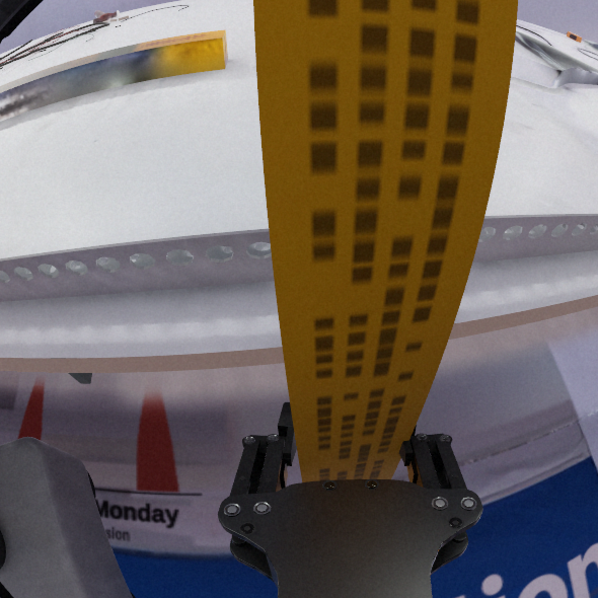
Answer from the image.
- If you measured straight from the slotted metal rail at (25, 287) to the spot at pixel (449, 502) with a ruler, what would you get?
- ~23.1 cm
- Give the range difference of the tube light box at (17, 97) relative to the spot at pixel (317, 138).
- ~27.9 cm
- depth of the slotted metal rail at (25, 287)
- ~16.7 cm
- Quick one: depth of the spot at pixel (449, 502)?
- ~10.2 cm
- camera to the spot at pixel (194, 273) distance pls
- ~17.2 cm
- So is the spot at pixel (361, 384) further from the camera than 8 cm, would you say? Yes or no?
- yes
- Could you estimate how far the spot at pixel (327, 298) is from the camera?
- ~8.4 cm
